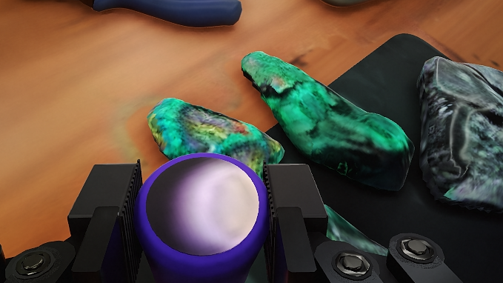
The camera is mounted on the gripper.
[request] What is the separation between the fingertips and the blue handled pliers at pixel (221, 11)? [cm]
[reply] 18.5 cm
